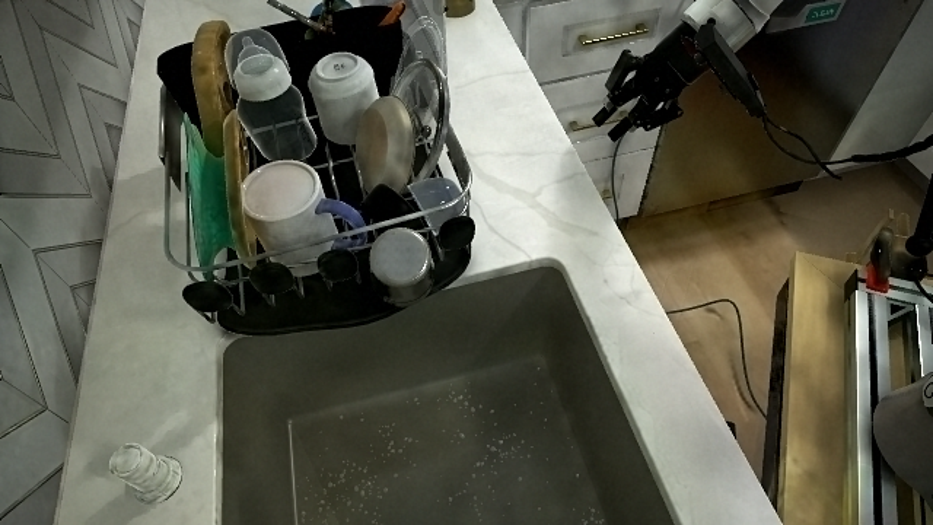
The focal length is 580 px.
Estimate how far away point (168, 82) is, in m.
0.710
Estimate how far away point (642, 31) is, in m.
1.249
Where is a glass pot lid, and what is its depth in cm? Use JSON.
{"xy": [430, 92], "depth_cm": 63.6}
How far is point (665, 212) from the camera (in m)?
1.894
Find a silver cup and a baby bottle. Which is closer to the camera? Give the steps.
Silver cup: at (395, 277), depth: about 53.6 cm
Baby bottle: at (293, 134), depth: about 70.4 cm
Compare the depths: 53.6 < 70.4
Answer: silver cup
